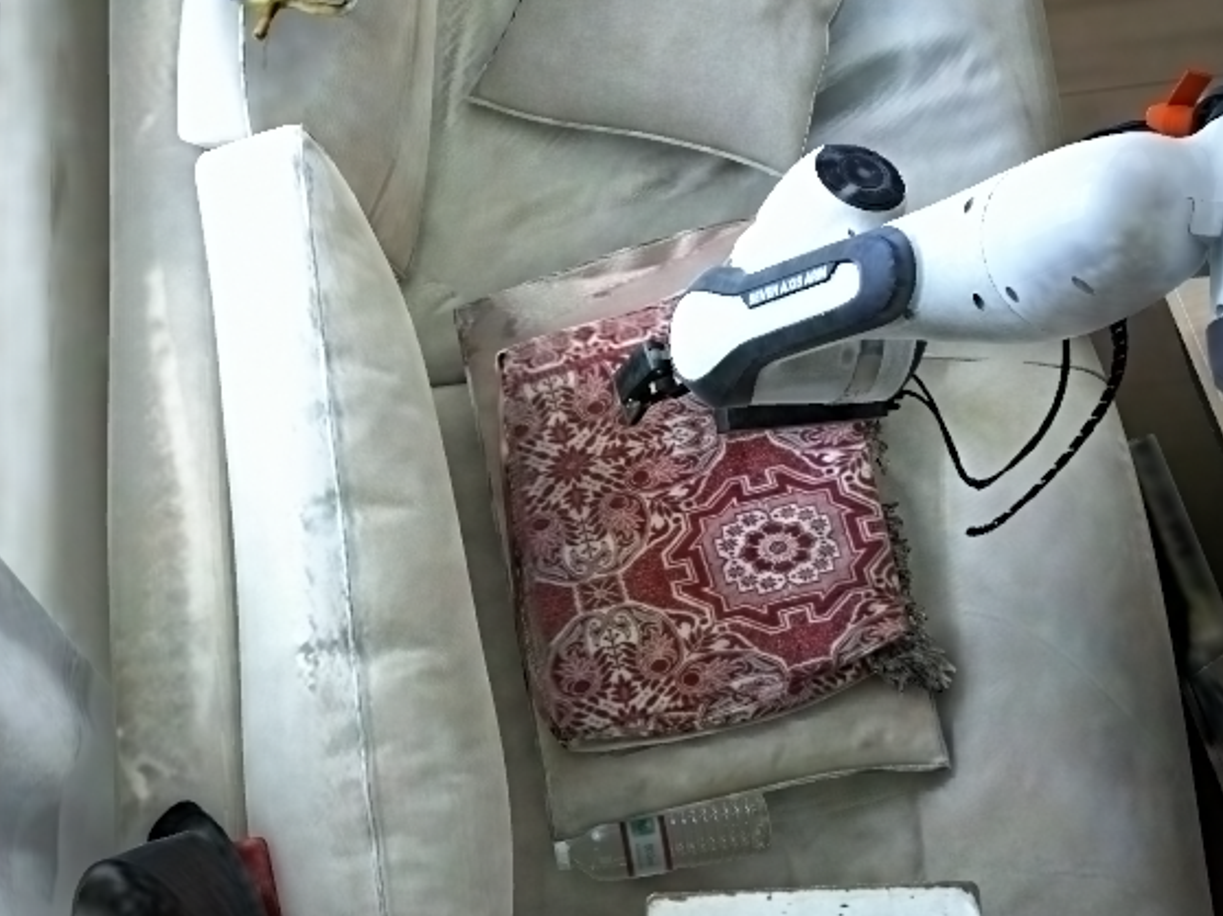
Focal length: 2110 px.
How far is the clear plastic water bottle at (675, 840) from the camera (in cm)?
195.5
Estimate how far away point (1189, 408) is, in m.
2.473
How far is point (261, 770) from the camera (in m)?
1.699
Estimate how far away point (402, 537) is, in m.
1.769
